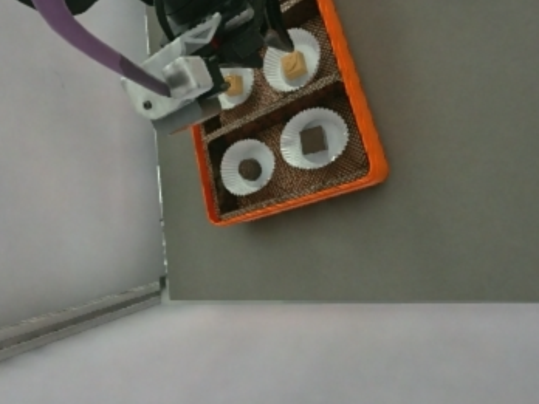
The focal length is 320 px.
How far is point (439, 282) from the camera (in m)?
0.299
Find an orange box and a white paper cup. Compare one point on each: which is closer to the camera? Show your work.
Orange box: at (383, 166), depth ~ 31.3 cm
White paper cup: at (290, 144), depth ~ 37.4 cm
Comparison: 31.3 < 37.4
Answer: orange box
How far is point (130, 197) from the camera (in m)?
0.545
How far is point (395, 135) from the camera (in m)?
0.331
